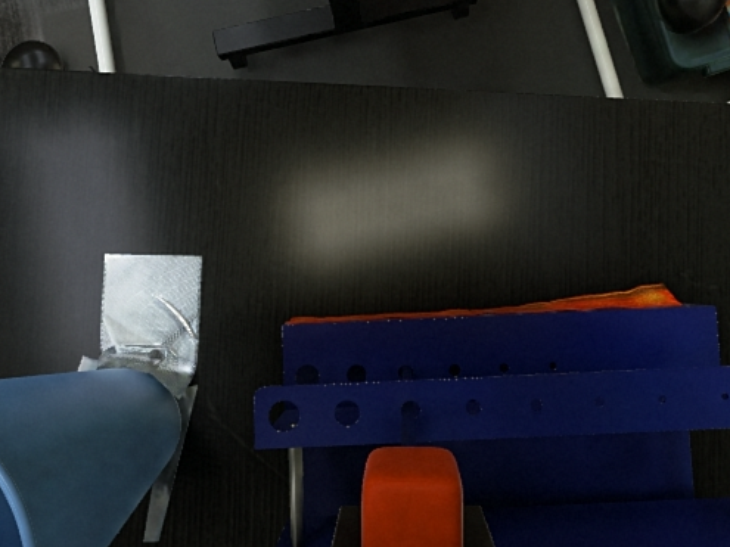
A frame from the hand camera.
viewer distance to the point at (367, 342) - 0.225 m
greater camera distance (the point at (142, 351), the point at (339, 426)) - The point at (142, 351)
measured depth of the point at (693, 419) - 0.170 m
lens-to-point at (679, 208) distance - 0.247 m
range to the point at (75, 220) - 0.263 m
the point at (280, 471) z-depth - 0.255 m
